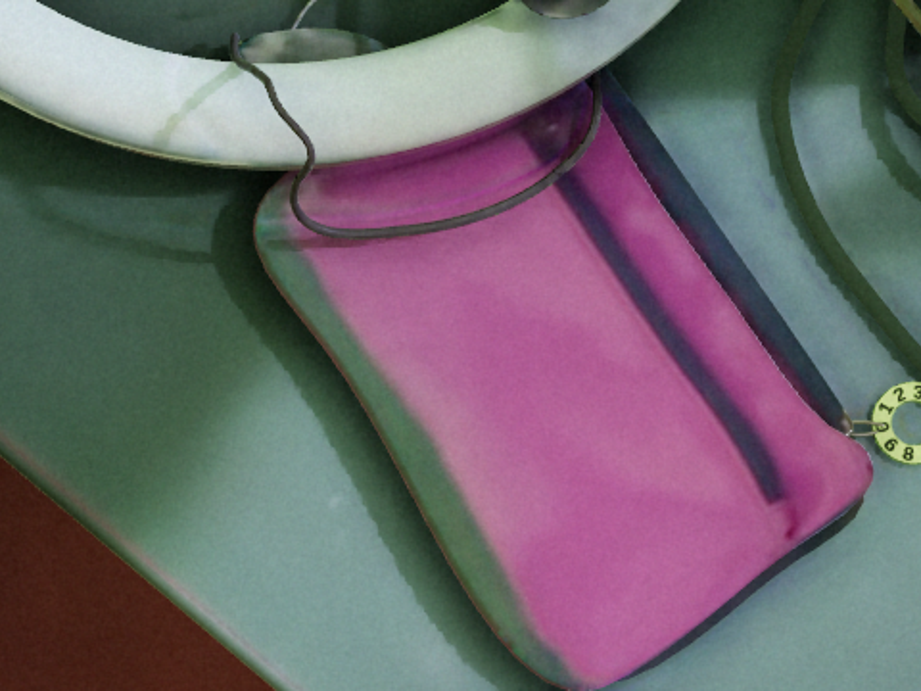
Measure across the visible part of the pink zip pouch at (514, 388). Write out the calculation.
Physical size ~ 10.7 cm
Opposite edges: (401, 474), (723, 231)
Apparent size = sqrt((723 - 401)**2 + (474 - 231)**2) = 403 px
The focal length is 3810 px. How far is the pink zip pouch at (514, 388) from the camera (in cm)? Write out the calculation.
Distance = focal length * physical size / apparent size = 3810 * 10.7 / 403 = 101.2 cm
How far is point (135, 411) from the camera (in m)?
1.020
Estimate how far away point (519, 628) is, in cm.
99.3
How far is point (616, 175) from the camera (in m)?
1.011
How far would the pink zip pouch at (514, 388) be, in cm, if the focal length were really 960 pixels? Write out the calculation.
Distance = focal length * physical size / apparent size = 960 * 10.7 / 403 = 25.5 cm
